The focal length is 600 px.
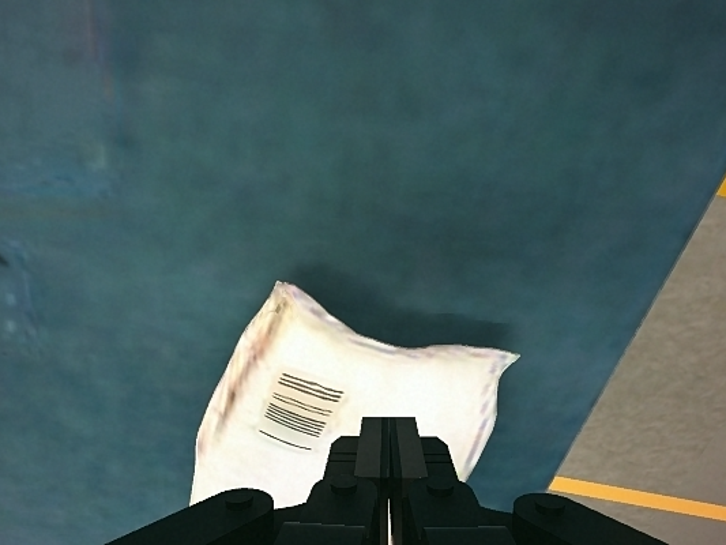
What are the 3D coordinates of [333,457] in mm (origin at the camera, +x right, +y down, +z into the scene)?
(-7, 42, 136)

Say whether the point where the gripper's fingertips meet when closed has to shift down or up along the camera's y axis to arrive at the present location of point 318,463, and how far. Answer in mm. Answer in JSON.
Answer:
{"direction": "down", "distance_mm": 26}

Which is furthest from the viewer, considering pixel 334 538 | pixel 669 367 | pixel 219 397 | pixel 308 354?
pixel 669 367

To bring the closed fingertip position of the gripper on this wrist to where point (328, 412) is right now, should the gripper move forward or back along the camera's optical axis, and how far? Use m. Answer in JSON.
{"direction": "forward", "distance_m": 0.065}

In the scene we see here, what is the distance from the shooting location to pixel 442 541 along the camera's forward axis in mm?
84

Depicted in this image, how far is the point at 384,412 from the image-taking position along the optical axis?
0.708 feet

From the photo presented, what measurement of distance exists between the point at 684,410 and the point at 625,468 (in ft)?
0.67

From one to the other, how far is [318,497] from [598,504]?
1577 millimetres

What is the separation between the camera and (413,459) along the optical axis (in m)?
0.12

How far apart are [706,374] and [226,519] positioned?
1.35 metres

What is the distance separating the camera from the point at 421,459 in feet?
0.41

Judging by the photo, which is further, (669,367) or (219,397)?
(669,367)

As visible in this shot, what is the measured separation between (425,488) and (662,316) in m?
1.19

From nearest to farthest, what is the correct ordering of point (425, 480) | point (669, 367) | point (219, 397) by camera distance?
point (425, 480)
point (219, 397)
point (669, 367)

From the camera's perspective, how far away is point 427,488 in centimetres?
10.9

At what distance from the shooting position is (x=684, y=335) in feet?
3.87

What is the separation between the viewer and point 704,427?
4.318 ft

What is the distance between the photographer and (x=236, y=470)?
0.24m

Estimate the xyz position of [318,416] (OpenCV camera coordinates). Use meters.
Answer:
(-0.016, 0.051, 0.214)

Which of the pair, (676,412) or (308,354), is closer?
(308,354)

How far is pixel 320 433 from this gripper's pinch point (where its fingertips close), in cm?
7.5

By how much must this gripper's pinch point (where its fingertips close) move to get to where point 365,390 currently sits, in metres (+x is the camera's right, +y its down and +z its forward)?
(-0.005, -0.006, 0.065)

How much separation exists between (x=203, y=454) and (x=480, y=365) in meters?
0.12

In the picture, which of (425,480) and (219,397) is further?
(219,397)

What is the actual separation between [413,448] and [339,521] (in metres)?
0.04

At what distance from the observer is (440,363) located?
0.21m

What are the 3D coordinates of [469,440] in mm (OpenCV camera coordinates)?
(39, 63, 224)
